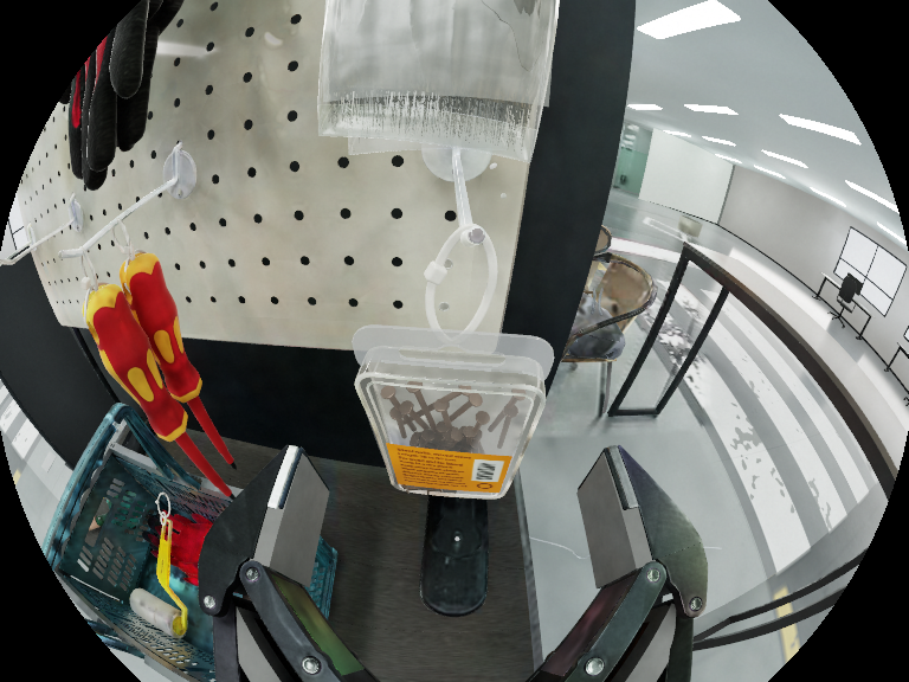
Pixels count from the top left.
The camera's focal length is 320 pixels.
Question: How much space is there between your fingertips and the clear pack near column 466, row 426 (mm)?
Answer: 12

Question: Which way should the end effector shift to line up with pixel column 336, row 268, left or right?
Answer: left

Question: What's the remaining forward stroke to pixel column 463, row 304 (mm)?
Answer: 109

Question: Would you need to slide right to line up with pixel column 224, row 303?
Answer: No

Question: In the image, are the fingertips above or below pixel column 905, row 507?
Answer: Above

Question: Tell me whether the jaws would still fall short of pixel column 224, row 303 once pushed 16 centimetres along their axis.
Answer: No

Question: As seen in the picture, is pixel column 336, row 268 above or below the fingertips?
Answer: Above

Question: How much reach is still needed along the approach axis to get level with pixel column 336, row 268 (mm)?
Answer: 109

